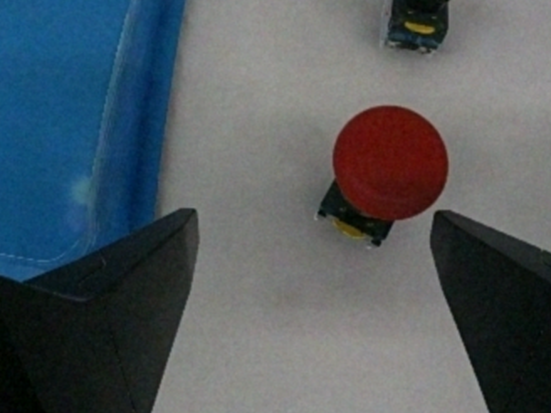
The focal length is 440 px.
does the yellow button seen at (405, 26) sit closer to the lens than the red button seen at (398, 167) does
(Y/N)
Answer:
N.
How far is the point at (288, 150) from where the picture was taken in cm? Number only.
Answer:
21.9
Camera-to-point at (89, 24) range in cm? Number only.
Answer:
19.8
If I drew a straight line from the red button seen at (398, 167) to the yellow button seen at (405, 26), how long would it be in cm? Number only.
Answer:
10.1
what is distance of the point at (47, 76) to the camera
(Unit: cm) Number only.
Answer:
19.2
